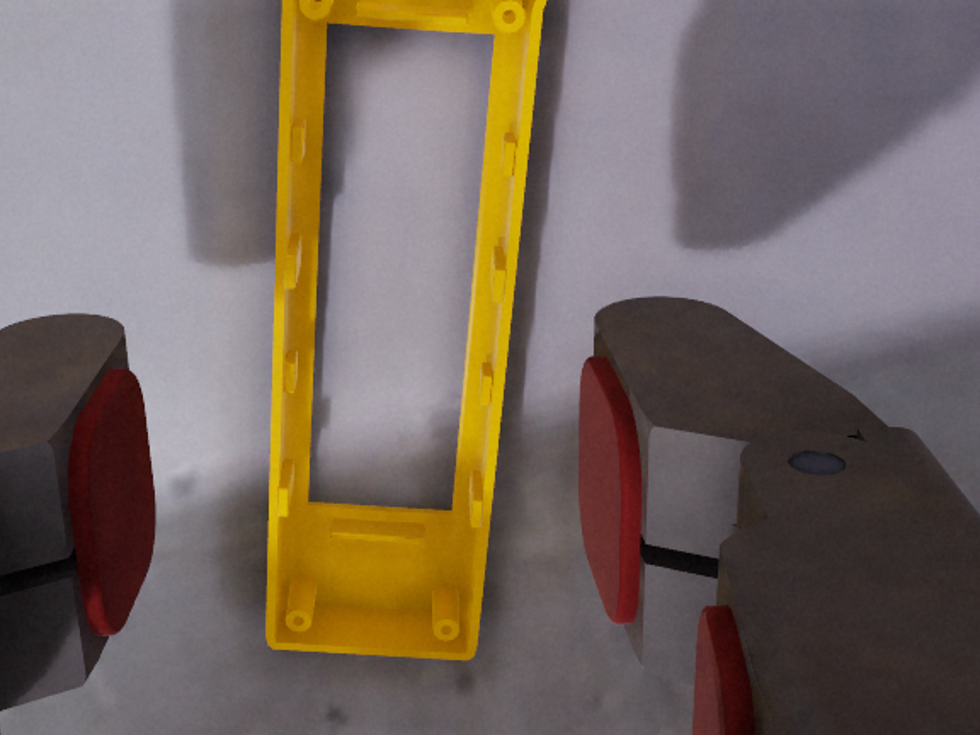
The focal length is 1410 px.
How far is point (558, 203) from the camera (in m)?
0.251
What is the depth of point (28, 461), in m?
0.165
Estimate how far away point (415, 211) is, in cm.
25.1
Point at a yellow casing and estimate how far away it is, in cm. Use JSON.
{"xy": [322, 565], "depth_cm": 27.5}
